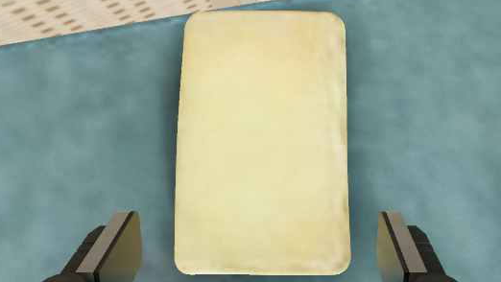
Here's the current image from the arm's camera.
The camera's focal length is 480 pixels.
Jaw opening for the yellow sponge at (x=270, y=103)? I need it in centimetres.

6.9

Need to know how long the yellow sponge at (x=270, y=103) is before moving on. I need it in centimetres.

10.8

